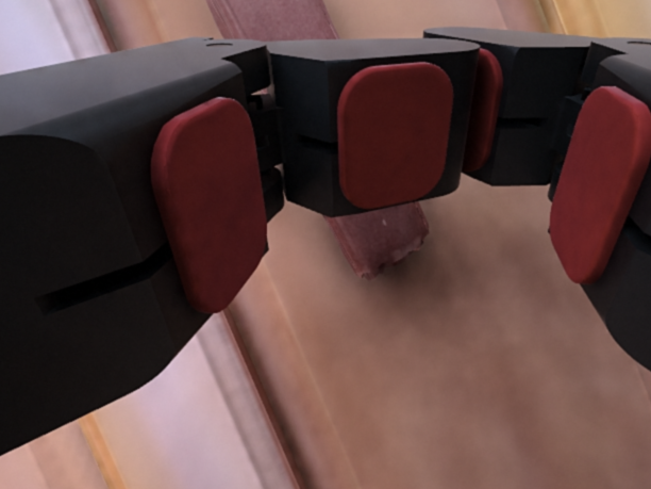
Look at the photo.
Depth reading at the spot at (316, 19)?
15.7 centimeters
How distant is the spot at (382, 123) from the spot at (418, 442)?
15.5 centimeters
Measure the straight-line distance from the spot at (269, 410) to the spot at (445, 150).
14.5 centimeters
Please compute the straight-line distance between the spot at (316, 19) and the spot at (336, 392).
15.7 centimeters
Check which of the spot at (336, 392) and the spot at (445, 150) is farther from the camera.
The spot at (336, 392)
